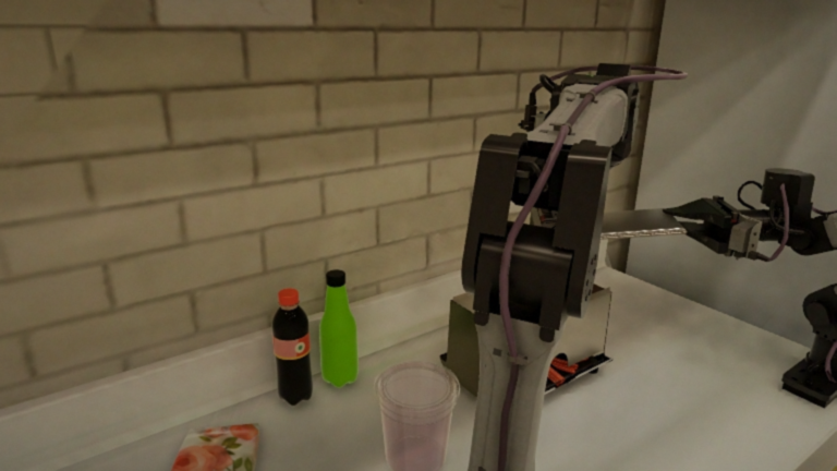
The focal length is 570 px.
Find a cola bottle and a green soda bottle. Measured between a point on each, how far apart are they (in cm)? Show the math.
Cola bottle: at (287, 321), depth: about 82.7 cm
Green soda bottle: at (342, 372), depth: about 90.4 cm
Difference in the image plane: about 11.7 cm
Depth difference = 90.4 - 82.7 = 7.7 cm
Distance = sqrt(difference in the image plane^2 + depth difference^2) = sqrt(11.7^2 + 7.7^2) = 14.0 cm
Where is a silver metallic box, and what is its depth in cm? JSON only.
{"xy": [633, 228], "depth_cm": 103.1}
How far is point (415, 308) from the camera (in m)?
1.07
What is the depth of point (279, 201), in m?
0.86
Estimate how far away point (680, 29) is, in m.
1.20
